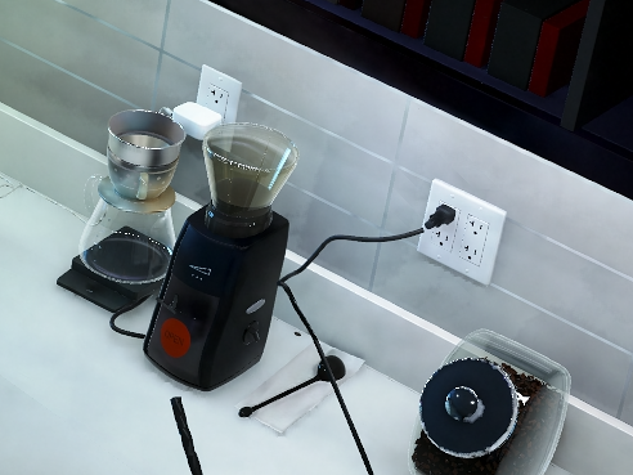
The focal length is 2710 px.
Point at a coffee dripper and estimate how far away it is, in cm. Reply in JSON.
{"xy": [146, 166], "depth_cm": 373.3}
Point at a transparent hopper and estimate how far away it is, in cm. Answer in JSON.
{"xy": [255, 151], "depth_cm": 353.5}
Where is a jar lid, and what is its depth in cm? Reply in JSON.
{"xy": [481, 391], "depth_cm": 345.0}
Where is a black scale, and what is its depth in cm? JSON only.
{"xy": [79, 281], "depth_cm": 382.6}
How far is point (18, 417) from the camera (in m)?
3.544
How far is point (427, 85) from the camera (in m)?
3.156
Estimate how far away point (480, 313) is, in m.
3.664
